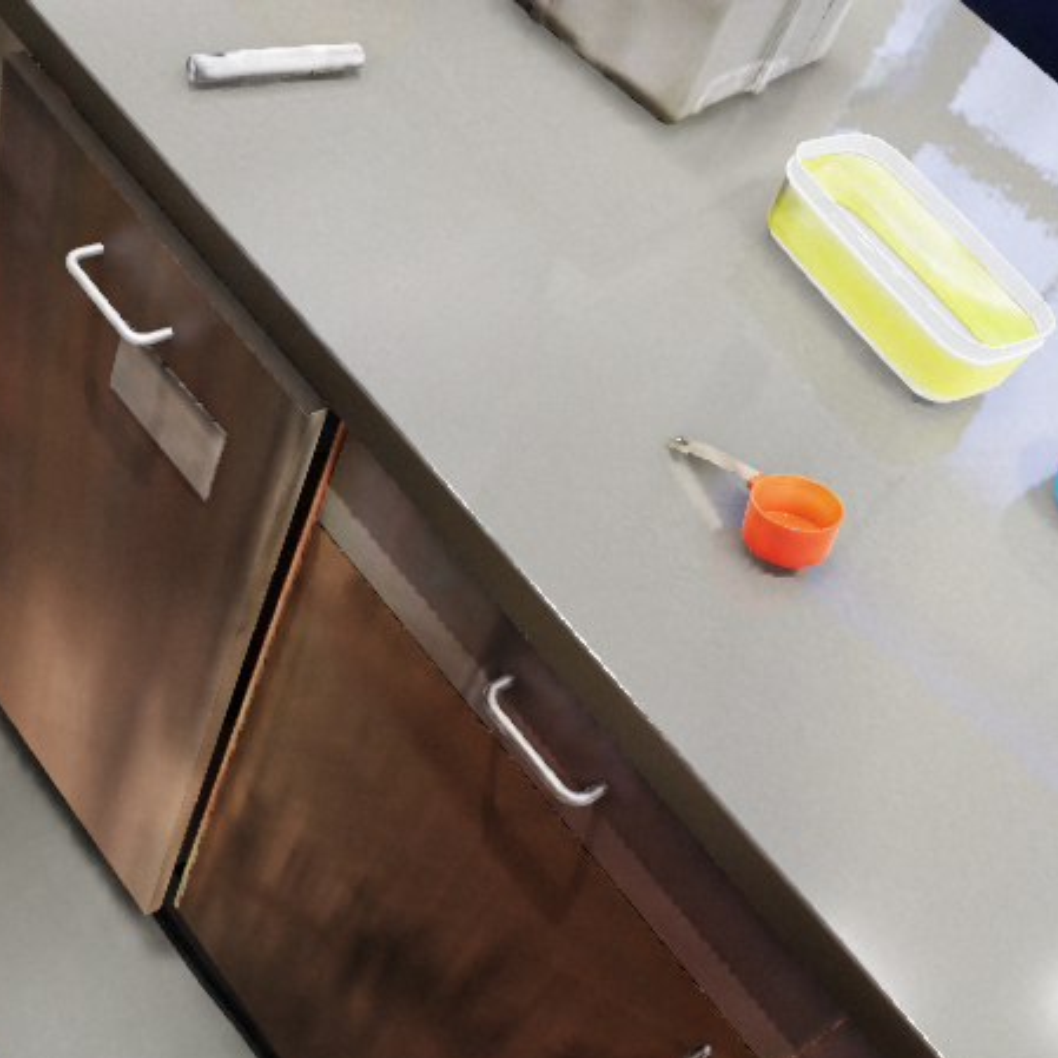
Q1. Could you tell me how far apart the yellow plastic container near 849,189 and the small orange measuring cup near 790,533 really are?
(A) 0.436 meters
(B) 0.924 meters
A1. (A) 0.436 meters

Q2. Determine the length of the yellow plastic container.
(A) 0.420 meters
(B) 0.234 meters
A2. (B) 0.234 meters

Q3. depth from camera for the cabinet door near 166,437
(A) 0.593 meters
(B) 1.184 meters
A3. (B) 1.184 meters

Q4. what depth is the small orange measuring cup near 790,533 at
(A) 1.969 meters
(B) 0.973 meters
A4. (B) 0.973 meters

